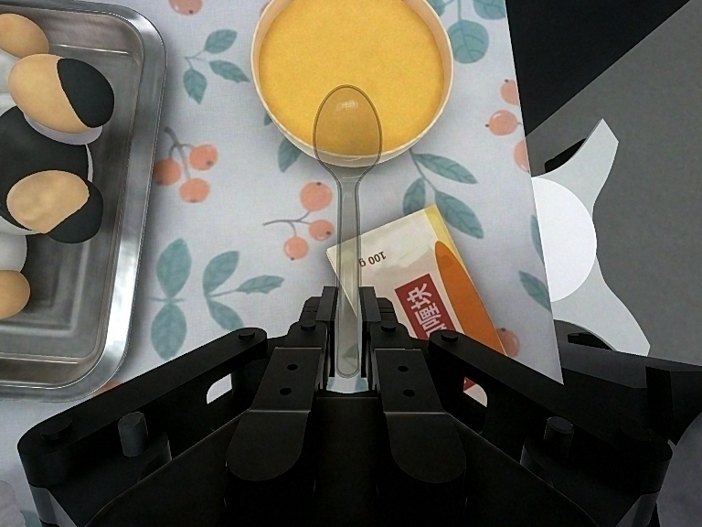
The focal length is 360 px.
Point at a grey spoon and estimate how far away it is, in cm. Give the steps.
Pixel: (345, 136)
Edges: (347, 84), (347, 378)
Size in the image = 378 - 84 = 294 px
True size ≈ 13.4 cm
Distance = focal length * true size / size in the image = 360 * 13.4 / 294 = 16.4 cm
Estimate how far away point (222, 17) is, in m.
0.263
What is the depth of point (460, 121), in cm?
26.6
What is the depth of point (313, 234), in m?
0.252
